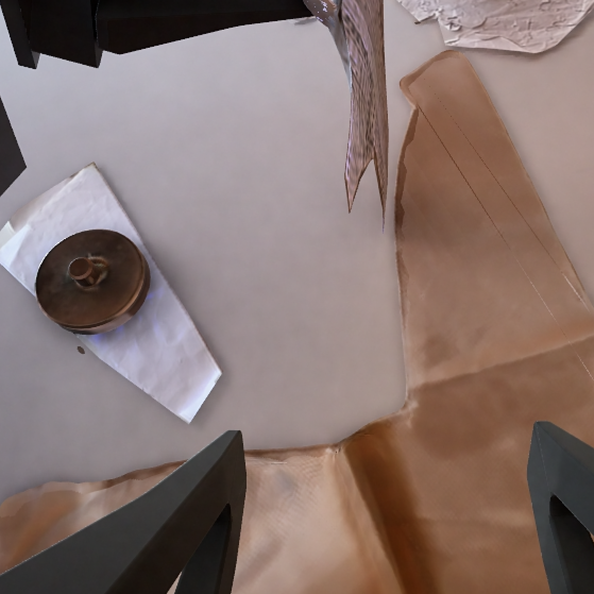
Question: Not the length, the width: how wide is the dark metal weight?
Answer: About 6.8 cm, judging by the image.

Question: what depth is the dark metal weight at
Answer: Estimated at 38.6 cm.

